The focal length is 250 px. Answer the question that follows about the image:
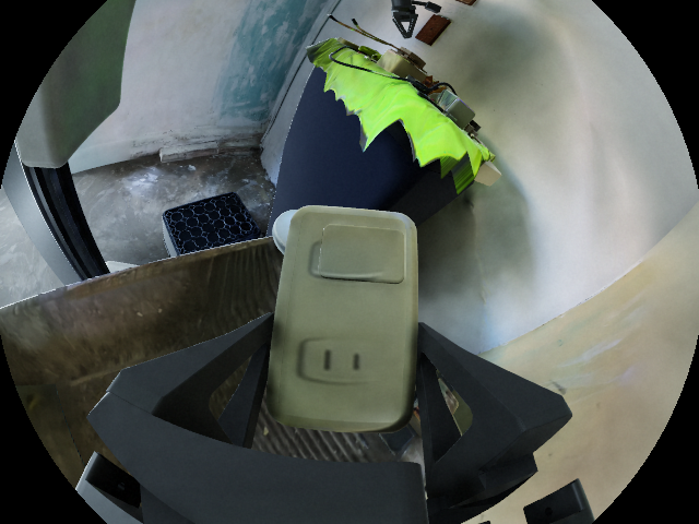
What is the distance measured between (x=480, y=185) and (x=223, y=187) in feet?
4.759

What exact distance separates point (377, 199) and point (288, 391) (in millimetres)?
457

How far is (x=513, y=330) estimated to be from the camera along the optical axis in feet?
2.013

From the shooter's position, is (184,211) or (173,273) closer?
(173,273)

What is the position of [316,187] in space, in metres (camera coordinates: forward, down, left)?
(0.674, -0.213, 0.095)

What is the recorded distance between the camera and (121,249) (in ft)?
2.805

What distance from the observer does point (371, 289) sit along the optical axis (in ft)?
0.351

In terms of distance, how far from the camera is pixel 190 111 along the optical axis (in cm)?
119.2

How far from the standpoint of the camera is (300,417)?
0.284 ft

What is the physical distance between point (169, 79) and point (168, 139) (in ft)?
1.425

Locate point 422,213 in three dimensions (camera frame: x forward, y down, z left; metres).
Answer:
(0.637, -0.132, -0.197)

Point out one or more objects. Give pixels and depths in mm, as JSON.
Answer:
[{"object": "brown wooden block", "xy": [442, 23], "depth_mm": 532}, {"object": "neon green cloth", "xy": [378, 103], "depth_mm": 394}]

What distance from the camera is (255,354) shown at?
0.317ft

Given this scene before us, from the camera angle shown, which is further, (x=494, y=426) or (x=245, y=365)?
(x=245, y=365)

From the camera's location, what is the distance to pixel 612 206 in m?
0.349

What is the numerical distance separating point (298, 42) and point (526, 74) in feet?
4.814

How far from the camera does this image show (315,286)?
4.19 inches

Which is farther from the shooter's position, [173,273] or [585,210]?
[585,210]
